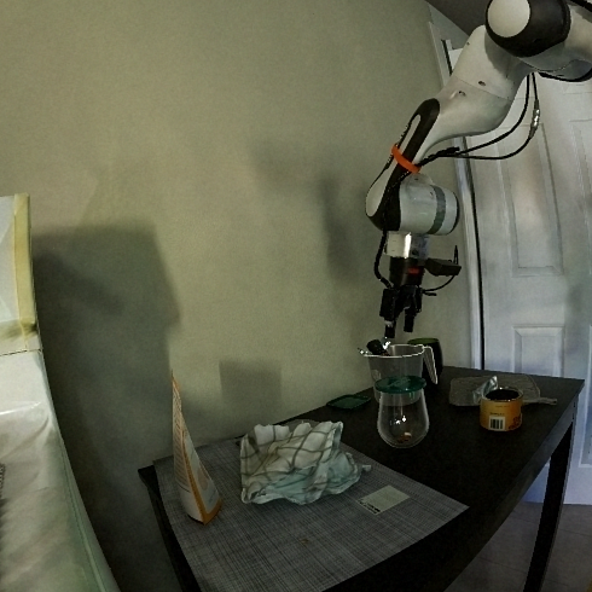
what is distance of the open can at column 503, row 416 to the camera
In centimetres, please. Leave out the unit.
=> 59.1
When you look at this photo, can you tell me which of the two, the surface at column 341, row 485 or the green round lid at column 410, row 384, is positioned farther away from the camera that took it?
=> green round lid at column 410, row 384
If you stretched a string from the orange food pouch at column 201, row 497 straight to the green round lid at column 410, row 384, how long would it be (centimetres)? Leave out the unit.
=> 36.7
